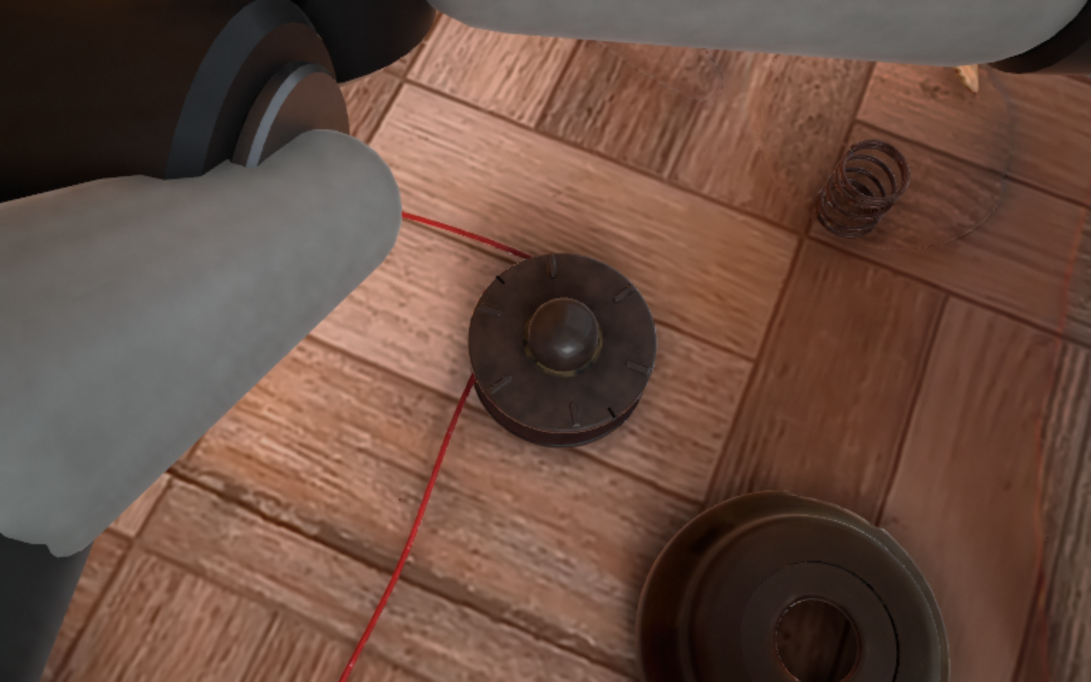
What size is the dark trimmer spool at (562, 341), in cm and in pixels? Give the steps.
Physical span ≈ 6.0 cm
Endpoints: (562, 252), (562, 448)
Apparent span = 448 − 252 = 196 px
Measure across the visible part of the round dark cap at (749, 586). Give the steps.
Physical span ≈ 7.9 cm
Endpoints: (643, 586), (928, 586)
Apparent span = 928 − 643 = 285 px
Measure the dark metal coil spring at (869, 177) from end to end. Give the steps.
Physical span ≈ 3.4 cm
Endpoints: (828, 230), (894, 147)
Apparent span = √((894 − 828)² + (230 − 147)²) = 106 px
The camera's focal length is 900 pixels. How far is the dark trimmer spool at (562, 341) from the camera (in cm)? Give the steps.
Depth = focal length × physical span / apparent span = 900 × 6.0 / 196 = 27.6 cm
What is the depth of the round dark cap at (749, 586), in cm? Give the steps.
Depth = focal length × physical span / apparent span = 900 × 7.9 / 285 = 24.9 cm
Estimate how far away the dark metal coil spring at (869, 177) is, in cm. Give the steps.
Depth = focal length × physical span / apparent span = 900 × 3.4 / 106 = 28.9 cm
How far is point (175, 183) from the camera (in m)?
0.109
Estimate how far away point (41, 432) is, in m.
0.085
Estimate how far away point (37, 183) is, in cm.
11.1
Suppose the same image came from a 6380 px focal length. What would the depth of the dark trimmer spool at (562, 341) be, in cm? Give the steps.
Depth = focal length × physical span / apparent span = 6380 × 6.0 / 196 = 195.3 cm
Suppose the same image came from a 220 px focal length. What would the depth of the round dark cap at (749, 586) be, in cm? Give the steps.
Depth = focal length × physical span / apparent span = 220 × 7.9 / 285 = 6.1 cm
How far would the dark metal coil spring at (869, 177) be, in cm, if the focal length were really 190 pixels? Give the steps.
Depth = focal length × physical span / apparent span = 190 × 3.4 / 106 = 6.1 cm
